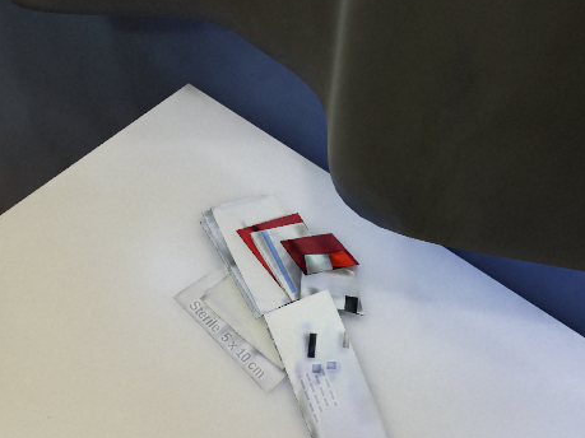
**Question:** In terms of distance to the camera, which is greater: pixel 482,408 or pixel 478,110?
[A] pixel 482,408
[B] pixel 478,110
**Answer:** A

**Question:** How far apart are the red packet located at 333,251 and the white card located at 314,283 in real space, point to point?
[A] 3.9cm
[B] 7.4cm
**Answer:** A

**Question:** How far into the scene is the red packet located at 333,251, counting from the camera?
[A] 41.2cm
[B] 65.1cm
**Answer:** B

